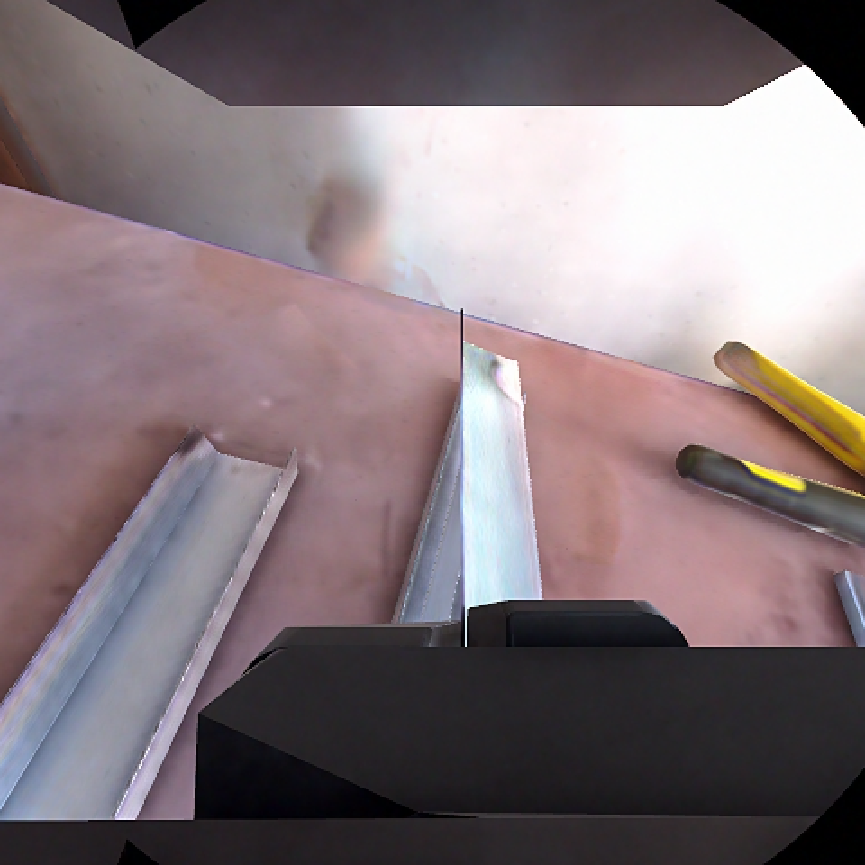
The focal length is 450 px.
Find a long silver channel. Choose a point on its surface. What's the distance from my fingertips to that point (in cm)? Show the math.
Where the fingertips would meet: pixel (463, 641), depth ≈ 12.1 cm
Long silver channel: pixel (128, 700), depth ≈ 15.8 cm
Ahead = object depth - fingertip depth = 15.8 - 12.1 = 3.7 cm
Right of the fingertips ≈ -11.8 cm
Down from the fingertips ≈ 3.8 cm
Straight-line distance = sqrt(ahead^2 + right^2 + down^2) = sqrt(3.7^2 + (-11.8)^2 + 3.8^2) = 12.9 cm
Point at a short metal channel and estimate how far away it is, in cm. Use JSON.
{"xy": [485, 532], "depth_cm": 15.3}
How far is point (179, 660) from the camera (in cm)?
16.8
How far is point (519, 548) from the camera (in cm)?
15.6
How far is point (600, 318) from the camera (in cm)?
103.0
